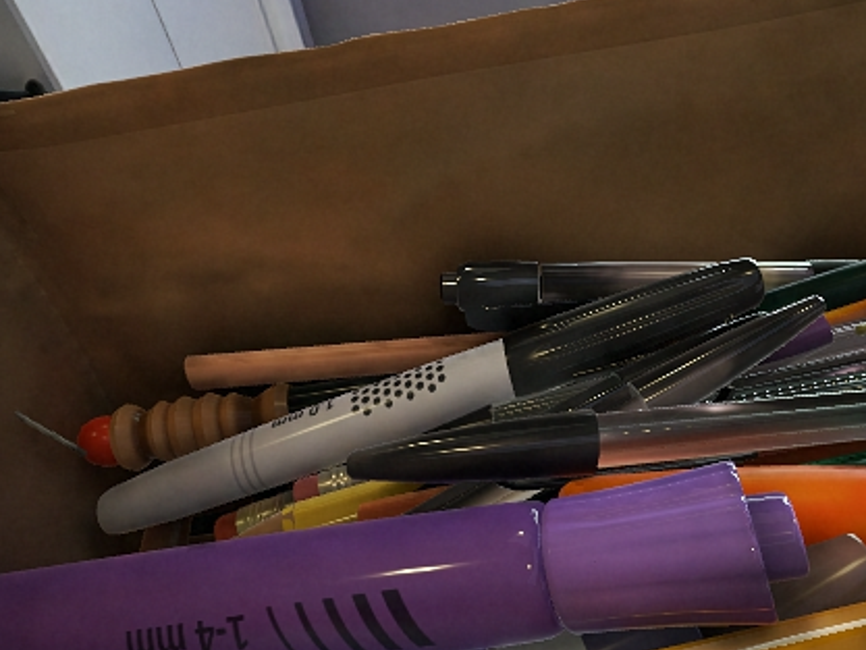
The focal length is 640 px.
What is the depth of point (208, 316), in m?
0.138
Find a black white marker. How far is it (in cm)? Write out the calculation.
Position in the image: (146, 499)
Edges: (97, 518), (763, 280)
Apparent size = sqrt((763 - 97)^2 + (518 - 280)^2) = 707 px
Real size: about 13.5 cm
Depth = focal length * real size / apparent size = 640 * 13.5 / 707 = 12.2 cm
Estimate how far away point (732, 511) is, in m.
0.067
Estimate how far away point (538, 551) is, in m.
0.072
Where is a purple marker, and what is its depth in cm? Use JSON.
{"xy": [136, 615], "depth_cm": 7.9}
